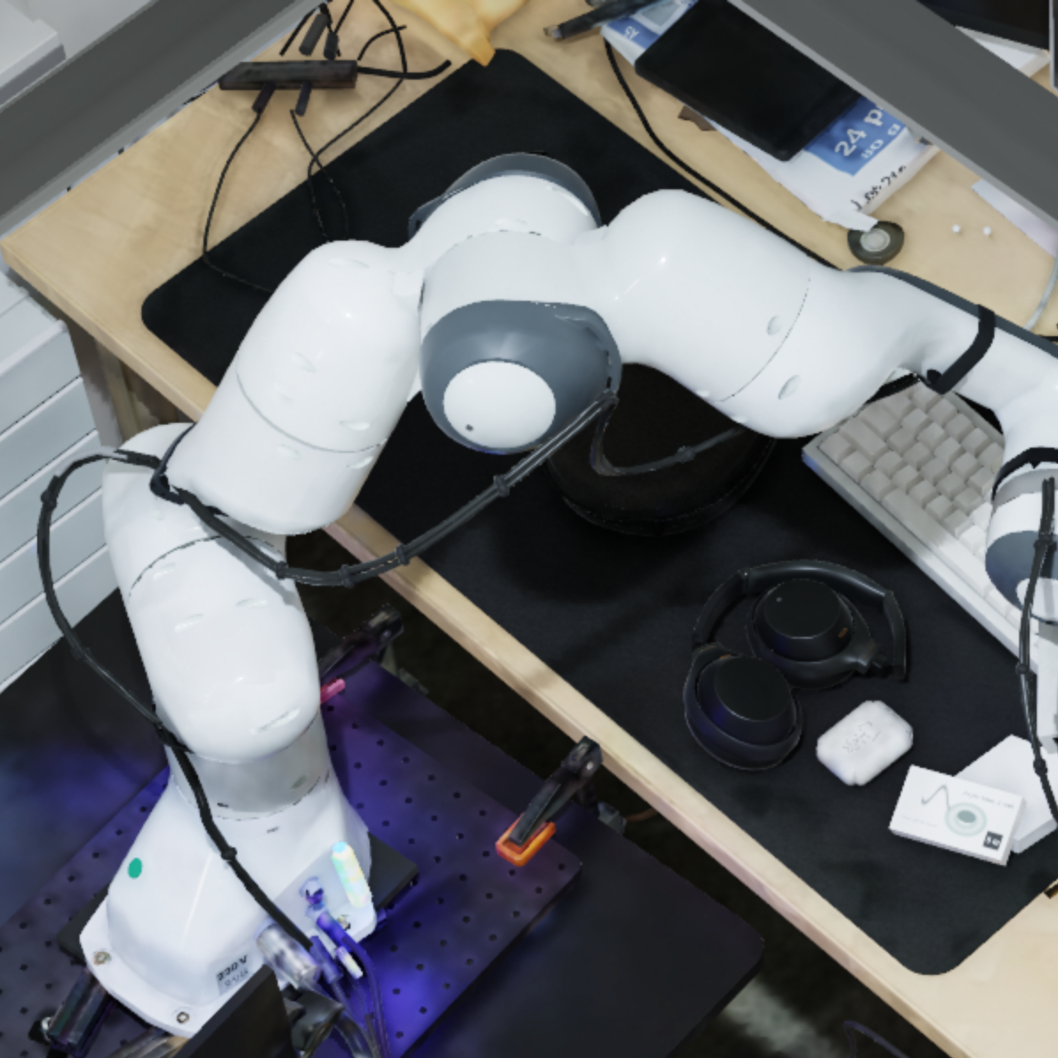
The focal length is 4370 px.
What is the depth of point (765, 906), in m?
4.003
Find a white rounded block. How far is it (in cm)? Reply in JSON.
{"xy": [864, 742], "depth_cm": 316.0}
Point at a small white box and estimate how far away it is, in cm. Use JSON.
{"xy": [954, 818], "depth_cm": 311.1}
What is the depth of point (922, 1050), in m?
3.903
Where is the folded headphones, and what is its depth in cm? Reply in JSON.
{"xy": [807, 641], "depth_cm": 318.1}
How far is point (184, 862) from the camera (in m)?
3.048
